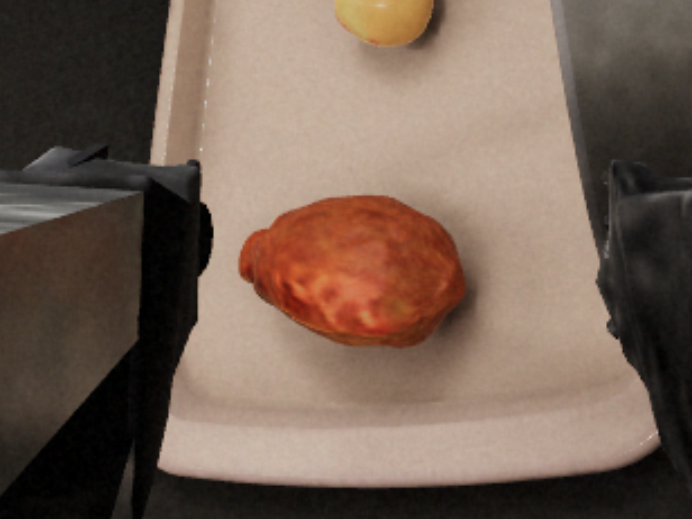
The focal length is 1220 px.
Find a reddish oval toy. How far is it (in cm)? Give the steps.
Location: (353, 252)
Edge pixels: (351, 196), (351, 345)
Span in the image = 345 - 196 = 149 px
Real span ~ 3.2 cm
Distance = focal length * real span / span in the image = 1220 * 3.2 / 149 = 26.2 cm
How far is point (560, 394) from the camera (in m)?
0.246
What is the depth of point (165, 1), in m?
0.379
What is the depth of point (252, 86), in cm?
33.7
